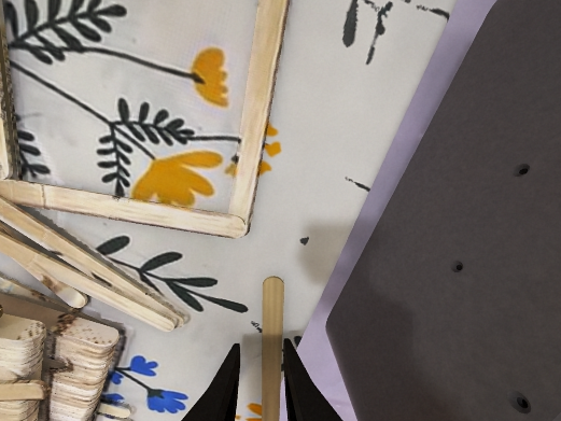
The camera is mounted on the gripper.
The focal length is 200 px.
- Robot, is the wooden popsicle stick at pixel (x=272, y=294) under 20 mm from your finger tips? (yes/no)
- No
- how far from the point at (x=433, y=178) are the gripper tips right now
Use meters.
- Approx. 0.226 m
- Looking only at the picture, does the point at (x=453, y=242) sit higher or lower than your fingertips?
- Higher
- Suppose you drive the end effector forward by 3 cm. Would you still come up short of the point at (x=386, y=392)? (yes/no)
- Yes
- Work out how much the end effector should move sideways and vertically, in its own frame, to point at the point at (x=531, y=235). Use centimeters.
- 16.7 cm right / 5.8 cm up
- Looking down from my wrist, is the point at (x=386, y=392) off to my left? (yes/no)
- No
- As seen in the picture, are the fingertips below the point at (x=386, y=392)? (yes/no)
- No
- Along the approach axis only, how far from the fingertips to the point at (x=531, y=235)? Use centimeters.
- Approx. 2.6 cm
